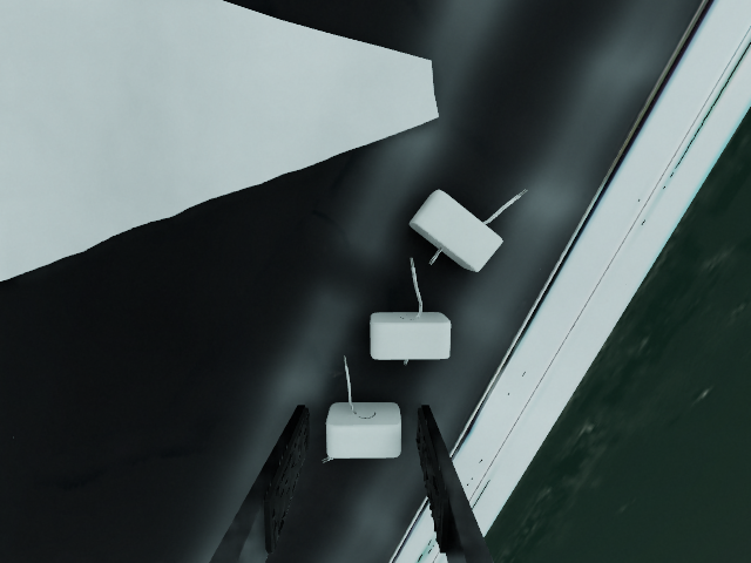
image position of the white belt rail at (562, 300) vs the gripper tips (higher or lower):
Higher
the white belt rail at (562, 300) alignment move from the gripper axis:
Right 10.6 cm / up 6.8 cm
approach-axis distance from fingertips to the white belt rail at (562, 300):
0.6 cm
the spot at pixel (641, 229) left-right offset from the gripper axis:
Right 14.3 cm
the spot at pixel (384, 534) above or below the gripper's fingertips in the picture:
Below
